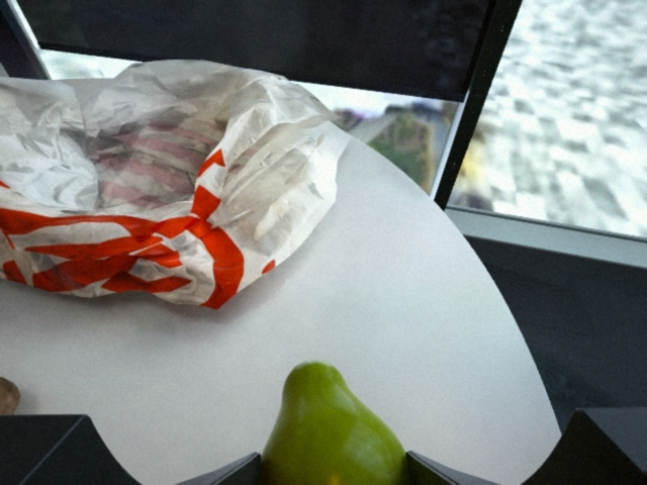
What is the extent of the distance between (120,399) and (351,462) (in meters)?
0.186

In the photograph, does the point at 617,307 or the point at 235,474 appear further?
the point at 617,307

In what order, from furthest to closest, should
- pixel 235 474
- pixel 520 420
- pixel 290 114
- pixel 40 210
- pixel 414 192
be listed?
pixel 414 192 > pixel 290 114 > pixel 40 210 > pixel 520 420 > pixel 235 474

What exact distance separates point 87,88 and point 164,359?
54.6cm

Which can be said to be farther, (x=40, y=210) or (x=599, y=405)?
(x=599, y=405)

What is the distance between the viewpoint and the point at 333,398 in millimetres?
152

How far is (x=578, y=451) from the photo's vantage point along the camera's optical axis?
4.7 cm

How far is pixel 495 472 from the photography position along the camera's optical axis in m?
0.210

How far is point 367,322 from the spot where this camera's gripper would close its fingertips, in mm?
144

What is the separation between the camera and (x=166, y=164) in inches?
15.90

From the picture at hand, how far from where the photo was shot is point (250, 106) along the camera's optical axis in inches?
11.58

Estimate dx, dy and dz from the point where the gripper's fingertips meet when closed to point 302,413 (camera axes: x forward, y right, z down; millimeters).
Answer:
(3, -12, -18)

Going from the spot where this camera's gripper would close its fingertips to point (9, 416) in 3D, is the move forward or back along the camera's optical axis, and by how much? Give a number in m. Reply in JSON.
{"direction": "back", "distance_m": 0.094}

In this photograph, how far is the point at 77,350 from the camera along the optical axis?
0.842 feet

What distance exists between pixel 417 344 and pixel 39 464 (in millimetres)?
256

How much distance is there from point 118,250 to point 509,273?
137.7cm

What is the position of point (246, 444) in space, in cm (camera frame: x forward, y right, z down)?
(21.7, -4.9, 12.7)

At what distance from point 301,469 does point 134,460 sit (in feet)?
0.480

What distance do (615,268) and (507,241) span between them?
40.4cm

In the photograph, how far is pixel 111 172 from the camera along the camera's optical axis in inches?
15.65

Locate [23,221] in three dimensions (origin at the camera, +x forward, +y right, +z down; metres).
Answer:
(0.254, -0.222, -0.015)

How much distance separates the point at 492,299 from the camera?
0.980 feet

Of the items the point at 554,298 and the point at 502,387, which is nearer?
the point at 502,387

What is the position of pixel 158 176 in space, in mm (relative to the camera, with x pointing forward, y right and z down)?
(393, -189, -76)

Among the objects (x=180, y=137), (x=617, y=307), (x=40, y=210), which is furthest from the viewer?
(x=617, y=307)

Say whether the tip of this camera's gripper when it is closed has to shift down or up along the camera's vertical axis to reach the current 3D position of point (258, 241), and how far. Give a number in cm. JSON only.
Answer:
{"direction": "up", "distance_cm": 9.1}

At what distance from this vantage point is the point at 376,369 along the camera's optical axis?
0.253 metres
